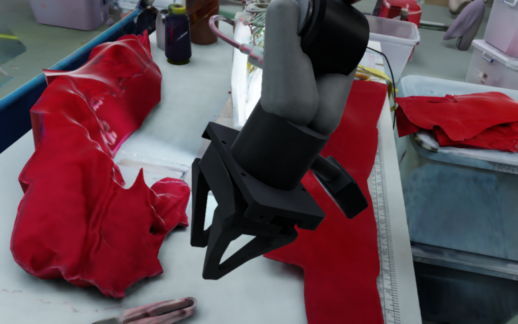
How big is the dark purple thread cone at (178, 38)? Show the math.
Physical size ≈ 11.8 cm
Opposite edges: (178, 4), (178, 65)
Size in pixels = 65 - 4 = 61 px
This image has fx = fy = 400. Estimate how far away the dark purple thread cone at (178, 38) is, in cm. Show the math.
Distance from the camera = focal length · physical size / size in pixels = 400 · 11.8 / 61 = 77.4 cm
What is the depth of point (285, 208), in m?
0.26
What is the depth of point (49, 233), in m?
0.40
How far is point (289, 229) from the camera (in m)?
0.30
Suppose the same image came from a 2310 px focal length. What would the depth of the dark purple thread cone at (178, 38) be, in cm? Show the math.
Distance from the camera = focal length · physical size / size in pixels = 2310 · 11.8 / 61 = 446.9 cm
